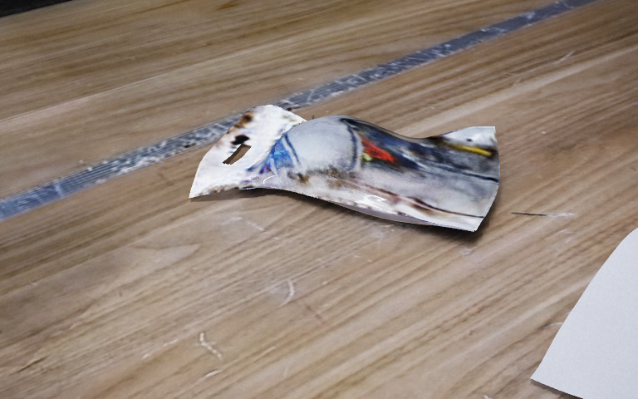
<question>Could you estimate how far point x=139, y=357 is from the camera in millimetres?</question>
<answer>448 mm</answer>
<question>What is the depth value of point x=403, y=298 in millimetres?</question>
<answer>487 mm</answer>
<question>Which is more close to camera, point x=419, y=277 or point x=317, y=46?</question>
<answer>point x=419, y=277</answer>
<question>Looking at this photo, what's the depth of point x=35, y=376 in millimetres?</question>
<answer>437 mm</answer>
<question>What's the 3D distance point x=317, y=46 to point x=139, y=357 in millimetres?</question>
<answer>361 mm</answer>
<question>Report the depth value at point x=324, y=253. I need it in millimetres.</question>
<answer>518 mm</answer>
<question>At what distance from the camera does point x=134, y=1 appear in millimetres?</question>
<answer>802 mm</answer>
